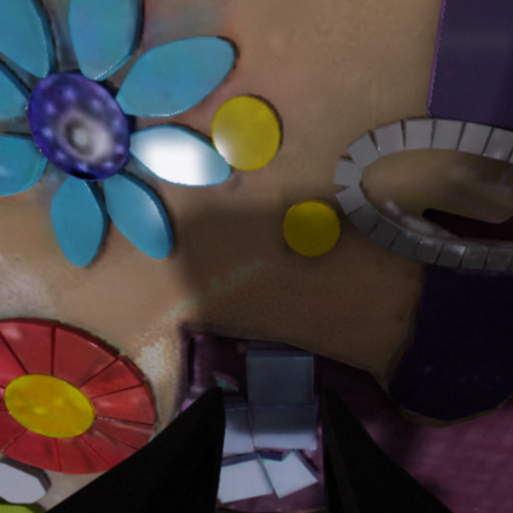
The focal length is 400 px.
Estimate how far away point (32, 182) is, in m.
0.09
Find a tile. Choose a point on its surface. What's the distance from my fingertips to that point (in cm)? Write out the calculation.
Where the fingertips would meet: at (272, 403), depth ~ 11.2 cm
Tile: at (271, 366), depth ~ 11.4 cm
Forward = object depth - fingertip depth = 11.4 - 11.2 = 0.2 cm
Right of the fingertips ~ -0.1 cm
Down from the fingertips ~ -1.0 cm
Distance = sqrt(forward**2 + right**2 + down**2) = sqrt(0.2**2 + (-0.1)**2 + (-1.0)**2) = 1.0 cm
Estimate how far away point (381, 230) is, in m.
0.09
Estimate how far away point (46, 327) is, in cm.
10.4
